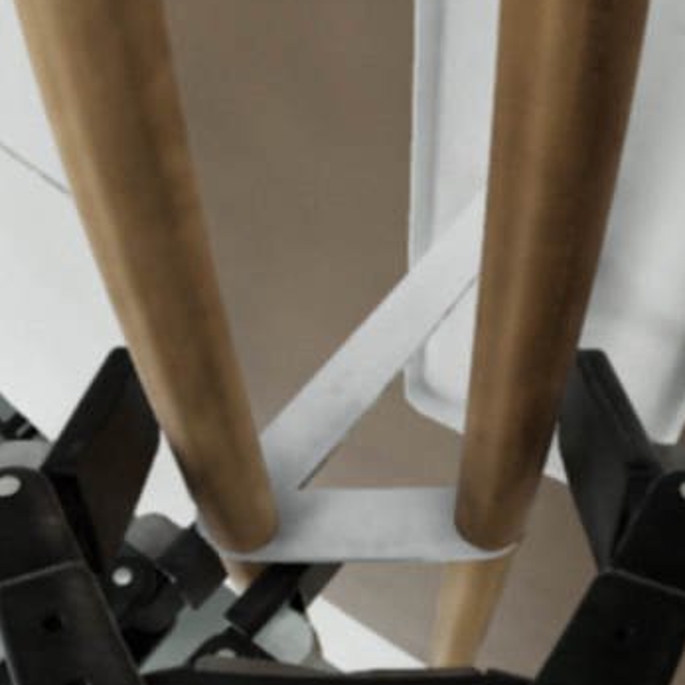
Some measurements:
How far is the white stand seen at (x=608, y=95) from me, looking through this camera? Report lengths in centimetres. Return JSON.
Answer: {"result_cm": 6.7}
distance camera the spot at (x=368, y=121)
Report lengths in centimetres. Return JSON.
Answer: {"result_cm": 31.5}
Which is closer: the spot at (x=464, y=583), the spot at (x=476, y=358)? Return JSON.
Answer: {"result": "spot at (x=476, y=358)"}
